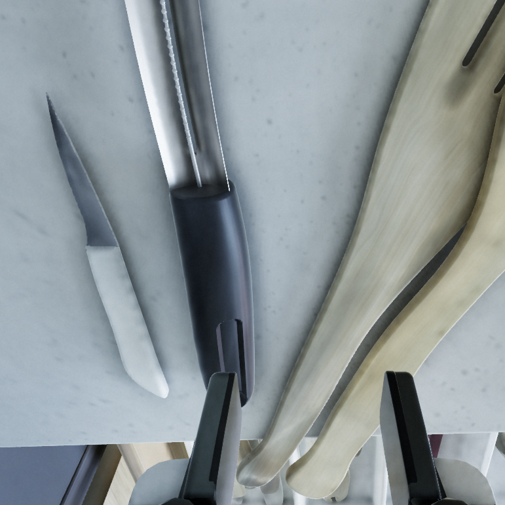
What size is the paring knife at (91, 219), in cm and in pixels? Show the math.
Physical size ~ 13.8 cm
Edge pixels: (48, 94), (151, 392)
Size in pixels = sqrt((151 - 48)**2 + (392 - 94)**2) = 315 px
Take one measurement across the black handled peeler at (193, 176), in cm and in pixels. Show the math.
Physical size ~ 2.1 cm
Edge pixels: (167, 182), (225, 171)
Size in pixels = sqrt((225 - 167)**2 + (182 - 171)**2) = 59 px
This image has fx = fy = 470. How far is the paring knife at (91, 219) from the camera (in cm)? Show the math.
Depth = focal length * physical size / size in pixels = 470 * 13.8 / 315 = 20.6 cm
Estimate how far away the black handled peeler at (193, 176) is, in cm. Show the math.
Depth = focal length * physical size / size in pixels = 470 * 2.1 / 59 = 16.7 cm
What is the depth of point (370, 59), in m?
0.15
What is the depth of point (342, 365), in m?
0.22
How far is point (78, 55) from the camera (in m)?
0.15
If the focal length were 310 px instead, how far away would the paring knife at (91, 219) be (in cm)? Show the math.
Depth = focal length * physical size / size in pixels = 310 * 13.8 / 315 = 13.6 cm
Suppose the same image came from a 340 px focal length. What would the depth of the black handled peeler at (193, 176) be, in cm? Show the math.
Depth = focal length * physical size / size in pixels = 340 * 2.1 / 59 = 12.1 cm
